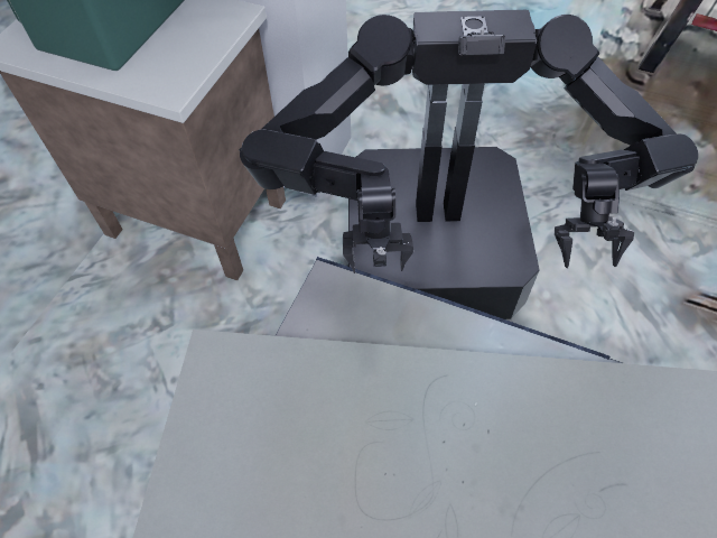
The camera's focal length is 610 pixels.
The camera's distance to the spot at x=529, y=367 comes out to 1.21 m.
From where the picture was taken, the spot at x=426, y=133 is about 1.72 m away.
The z-distance from the camera to the spot at x=350, y=299 is 1.31 m.
The camera sees the spot at x=517, y=350 at a depth of 1.24 m.
